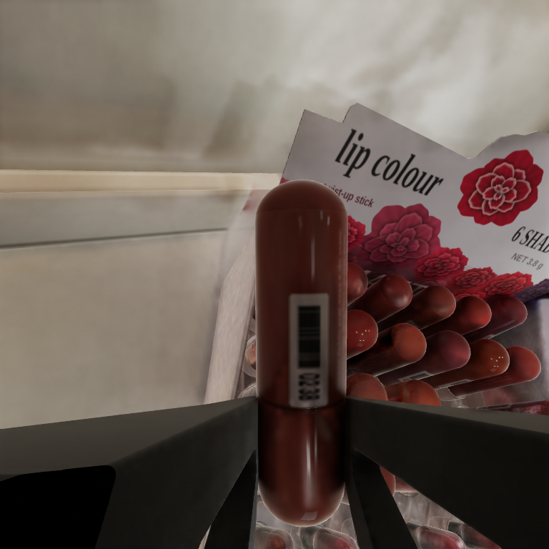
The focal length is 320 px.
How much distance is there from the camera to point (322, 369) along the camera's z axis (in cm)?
6.7

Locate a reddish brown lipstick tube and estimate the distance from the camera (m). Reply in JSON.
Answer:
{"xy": [302, 319], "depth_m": 0.066}

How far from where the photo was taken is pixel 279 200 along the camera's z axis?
0.07m

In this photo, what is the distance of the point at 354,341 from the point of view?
156 mm

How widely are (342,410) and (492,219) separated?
0.548 ft

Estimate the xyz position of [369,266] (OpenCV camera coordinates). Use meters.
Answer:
(0.060, -0.005, 0.203)

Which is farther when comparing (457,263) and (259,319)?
(457,263)

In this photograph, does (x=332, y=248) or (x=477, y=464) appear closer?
(x=477, y=464)

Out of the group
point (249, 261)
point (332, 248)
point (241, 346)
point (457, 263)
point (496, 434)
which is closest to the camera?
point (496, 434)

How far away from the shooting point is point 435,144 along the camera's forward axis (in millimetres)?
153

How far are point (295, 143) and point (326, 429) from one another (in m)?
0.12

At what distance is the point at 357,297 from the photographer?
17.5 cm

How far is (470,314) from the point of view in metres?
0.20

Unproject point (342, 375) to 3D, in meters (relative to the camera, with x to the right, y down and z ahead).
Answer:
(0.015, 0.023, 0.071)

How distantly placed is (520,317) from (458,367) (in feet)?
0.25

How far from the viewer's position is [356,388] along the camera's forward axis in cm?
14.1

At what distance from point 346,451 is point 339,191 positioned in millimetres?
120

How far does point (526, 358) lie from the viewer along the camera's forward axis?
0.634 ft
